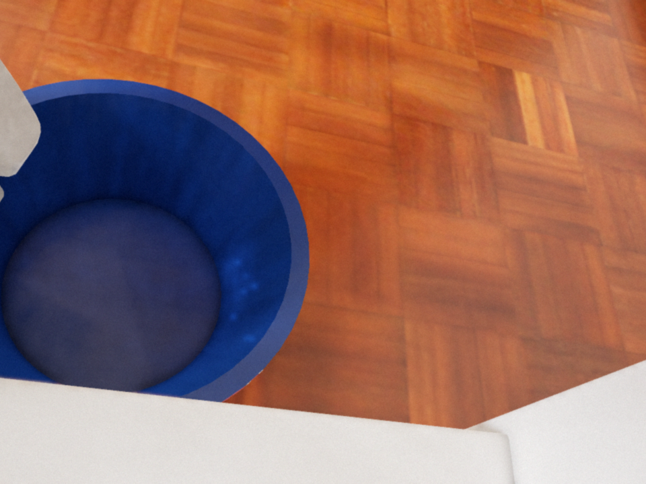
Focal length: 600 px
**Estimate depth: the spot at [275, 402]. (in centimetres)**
Approx. 49.8 cm

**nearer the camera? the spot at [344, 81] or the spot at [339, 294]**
The spot at [339, 294]

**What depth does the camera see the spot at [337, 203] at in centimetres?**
Approx. 61.5 cm

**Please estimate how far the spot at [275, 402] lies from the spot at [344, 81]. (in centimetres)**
Approx. 38.2 cm

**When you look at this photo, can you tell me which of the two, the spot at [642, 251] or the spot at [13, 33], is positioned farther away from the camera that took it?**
The spot at [642, 251]

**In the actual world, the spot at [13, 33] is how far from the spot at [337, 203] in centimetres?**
Approx. 36.2 cm

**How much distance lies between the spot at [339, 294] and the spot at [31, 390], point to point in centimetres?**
Approx. 41.5 cm

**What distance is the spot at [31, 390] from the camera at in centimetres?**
Approx. 16.1 cm

